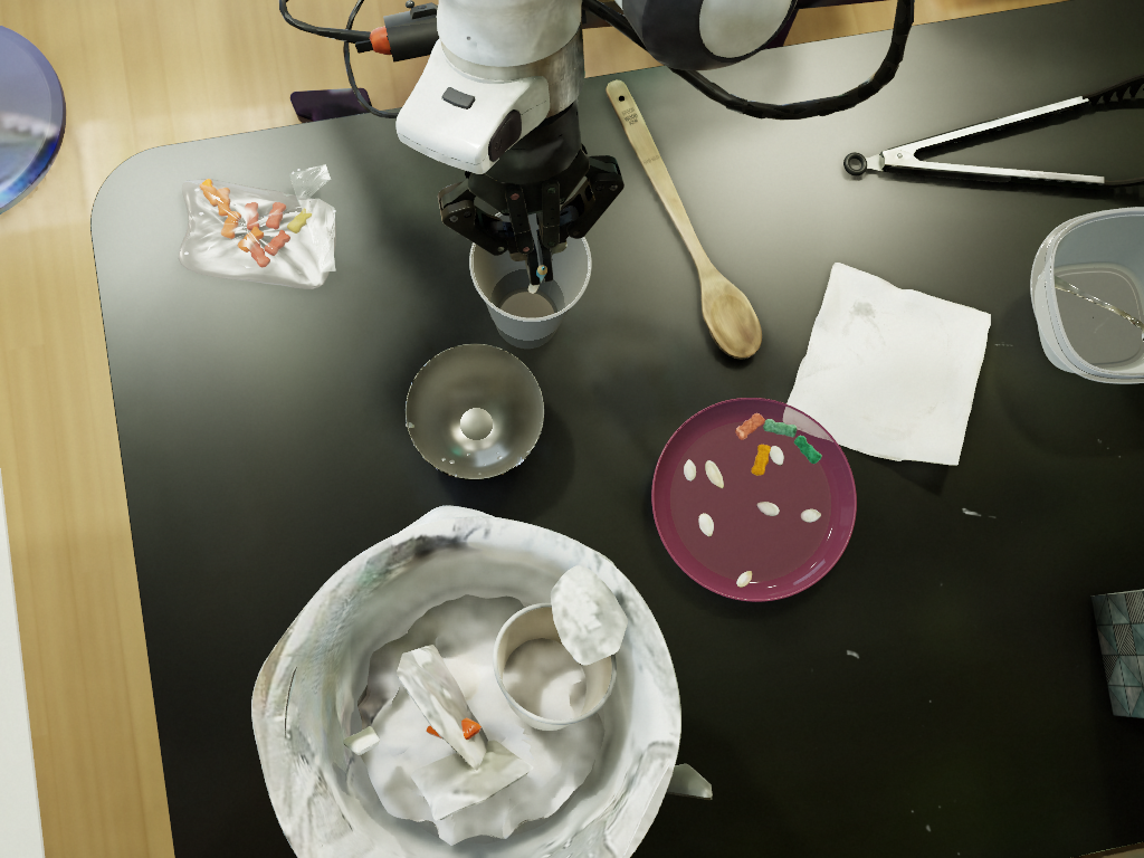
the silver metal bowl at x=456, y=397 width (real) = 12.2 centimeters
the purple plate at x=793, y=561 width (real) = 18.8 centimeters
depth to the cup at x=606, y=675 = 92.3 centimeters
